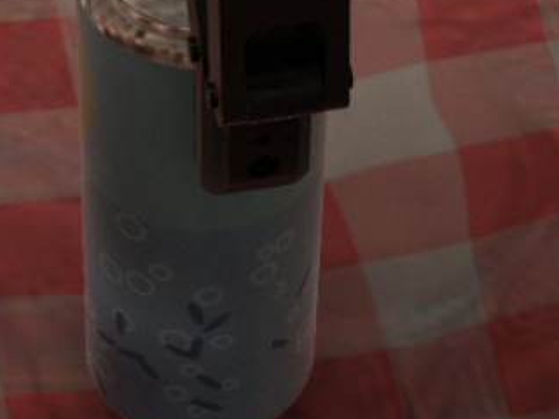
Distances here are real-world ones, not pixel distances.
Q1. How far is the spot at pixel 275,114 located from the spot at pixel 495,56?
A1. I'd say 0.263 m.

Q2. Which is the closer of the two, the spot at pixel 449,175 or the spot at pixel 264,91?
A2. The spot at pixel 264,91 is nearer.

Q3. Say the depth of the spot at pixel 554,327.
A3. It's 0.837 m away.

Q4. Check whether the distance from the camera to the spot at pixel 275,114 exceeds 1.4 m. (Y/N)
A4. N

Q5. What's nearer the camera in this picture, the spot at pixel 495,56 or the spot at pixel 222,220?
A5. The spot at pixel 222,220 sits closer.

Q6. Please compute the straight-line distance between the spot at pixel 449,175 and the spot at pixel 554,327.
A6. Close to 0.054 m.

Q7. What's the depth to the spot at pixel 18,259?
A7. It's about 0.848 m away.

